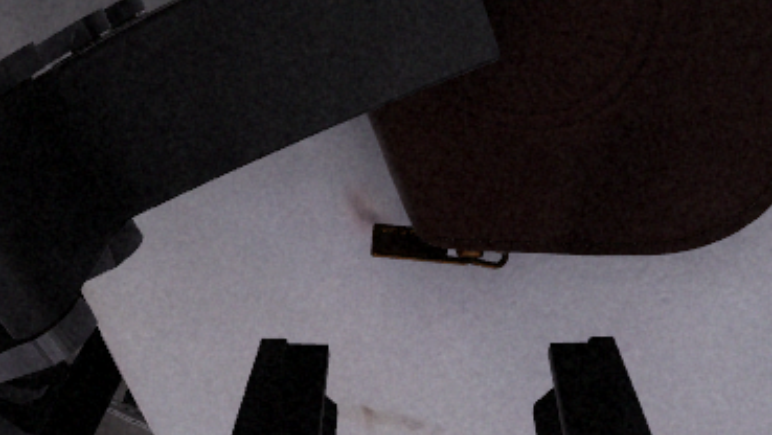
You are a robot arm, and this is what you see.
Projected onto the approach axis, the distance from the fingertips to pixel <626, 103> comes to 0.5 inches.
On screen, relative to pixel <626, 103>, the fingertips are lower.
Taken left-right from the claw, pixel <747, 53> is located 1.8 inches to the right.
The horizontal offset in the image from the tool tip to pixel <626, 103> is 1.2 inches to the right.
